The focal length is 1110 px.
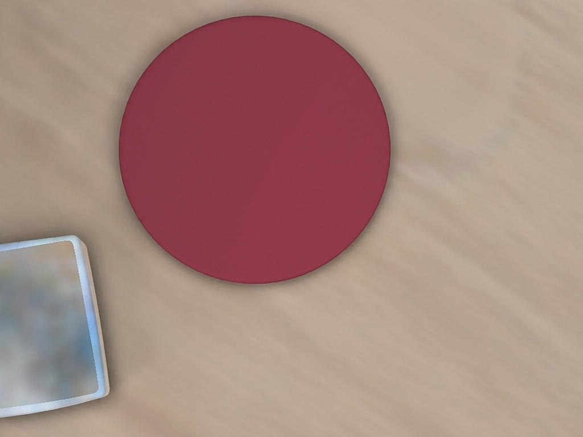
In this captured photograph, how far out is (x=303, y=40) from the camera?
1.218 feet

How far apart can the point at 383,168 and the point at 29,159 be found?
0.386 feet

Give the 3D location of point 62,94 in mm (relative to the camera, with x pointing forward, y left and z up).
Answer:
(373, 77, 42)

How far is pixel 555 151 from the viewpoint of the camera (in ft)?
1.226

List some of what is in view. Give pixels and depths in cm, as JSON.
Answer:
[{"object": "red round coaster", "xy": [307, 140], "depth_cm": 36.7}]

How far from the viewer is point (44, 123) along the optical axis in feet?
1.219

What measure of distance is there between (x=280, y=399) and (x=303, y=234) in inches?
2.14

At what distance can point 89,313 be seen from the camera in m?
0.342

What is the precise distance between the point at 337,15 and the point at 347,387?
12.6cm

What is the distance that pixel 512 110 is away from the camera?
1.231ft

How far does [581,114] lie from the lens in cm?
37.5

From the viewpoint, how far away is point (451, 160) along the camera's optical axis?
37.3 centimetres

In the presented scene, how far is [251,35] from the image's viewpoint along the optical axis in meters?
0.371

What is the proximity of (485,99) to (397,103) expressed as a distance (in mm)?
30

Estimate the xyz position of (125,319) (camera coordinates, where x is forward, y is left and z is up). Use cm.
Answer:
(36.5, 5.4, -3.3)
